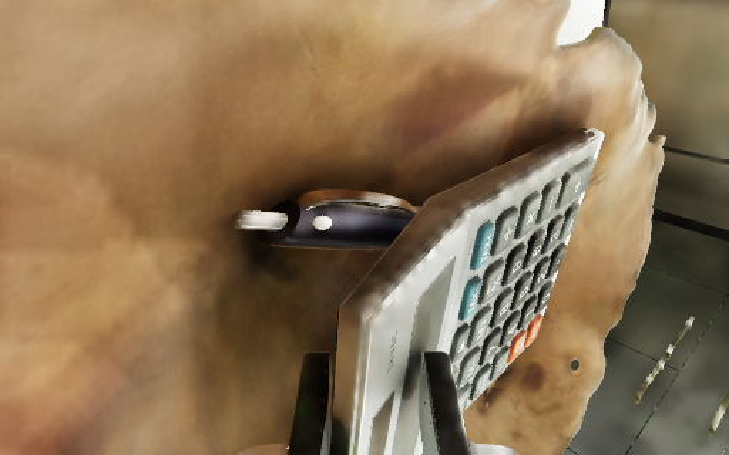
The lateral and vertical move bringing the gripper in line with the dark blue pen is 0.01 meters left and 0.04 meters up.
